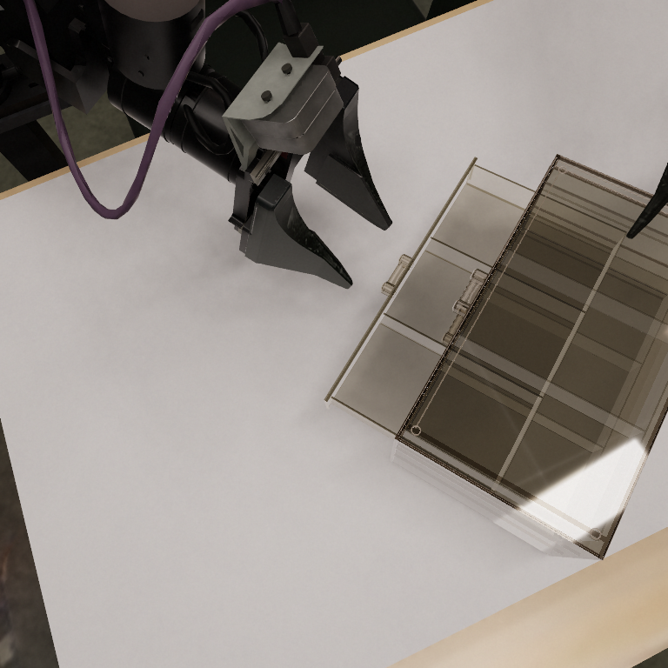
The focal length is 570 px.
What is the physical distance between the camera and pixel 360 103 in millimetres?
568

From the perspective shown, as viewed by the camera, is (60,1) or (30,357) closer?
(60,1)

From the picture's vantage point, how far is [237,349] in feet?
1.60

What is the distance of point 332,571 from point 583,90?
49.6 centimetres

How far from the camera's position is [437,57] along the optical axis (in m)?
0.58

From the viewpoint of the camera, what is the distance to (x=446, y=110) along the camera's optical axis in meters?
0.56

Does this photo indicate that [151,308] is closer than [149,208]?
Yes

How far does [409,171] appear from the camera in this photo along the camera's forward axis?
537 millimetres

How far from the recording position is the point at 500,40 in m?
0.58

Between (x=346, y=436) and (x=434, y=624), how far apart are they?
0.15 meters

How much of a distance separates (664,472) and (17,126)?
26.39 inches

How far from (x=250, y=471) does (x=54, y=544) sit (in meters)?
0.16

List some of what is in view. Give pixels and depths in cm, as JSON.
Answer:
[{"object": "smoky clear drawer box", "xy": [516, 290], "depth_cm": 37.9}]

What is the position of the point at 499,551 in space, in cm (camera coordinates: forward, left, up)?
(42.1, -12.2, -16.0)

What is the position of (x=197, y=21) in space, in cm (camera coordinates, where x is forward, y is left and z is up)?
(30.9, 7.3, 16.8)

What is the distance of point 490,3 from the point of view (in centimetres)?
60.1

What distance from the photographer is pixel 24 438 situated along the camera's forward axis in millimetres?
474
